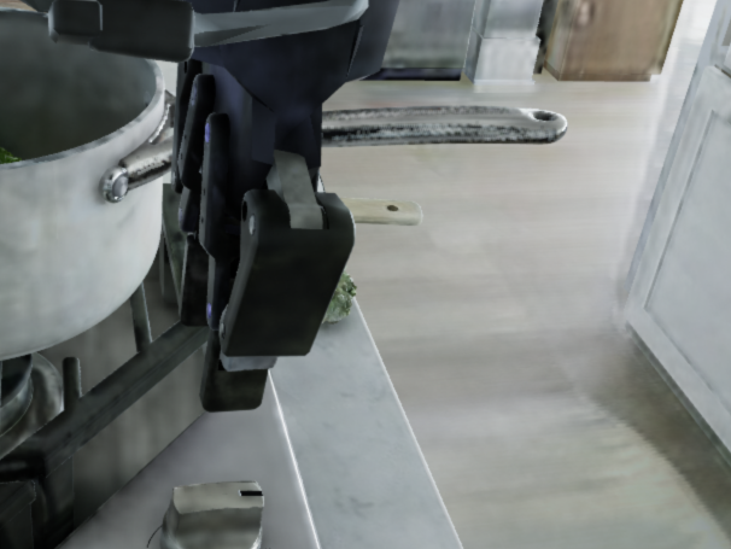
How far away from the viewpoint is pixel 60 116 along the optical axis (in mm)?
560

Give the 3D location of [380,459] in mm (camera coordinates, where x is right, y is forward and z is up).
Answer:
(8, 507, -95)

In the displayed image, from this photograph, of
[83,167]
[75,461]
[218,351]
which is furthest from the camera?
[75,461]

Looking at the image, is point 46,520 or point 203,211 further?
point 46,520

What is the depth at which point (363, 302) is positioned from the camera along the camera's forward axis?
2.26m

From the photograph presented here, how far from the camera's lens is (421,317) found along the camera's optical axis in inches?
88.08

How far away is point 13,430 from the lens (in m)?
0.49

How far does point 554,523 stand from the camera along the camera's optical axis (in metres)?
1.77

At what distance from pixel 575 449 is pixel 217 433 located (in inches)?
60.79

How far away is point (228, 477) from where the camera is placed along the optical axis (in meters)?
0.47

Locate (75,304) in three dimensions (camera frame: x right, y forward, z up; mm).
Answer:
(-130, 440, -14)

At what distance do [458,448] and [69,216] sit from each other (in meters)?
1.55

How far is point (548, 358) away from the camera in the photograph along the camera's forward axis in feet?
7.11

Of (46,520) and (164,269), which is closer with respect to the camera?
(46,520)

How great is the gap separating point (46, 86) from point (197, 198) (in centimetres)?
25.2

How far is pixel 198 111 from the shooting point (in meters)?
0.32

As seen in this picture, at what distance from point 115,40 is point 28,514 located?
1.094ft
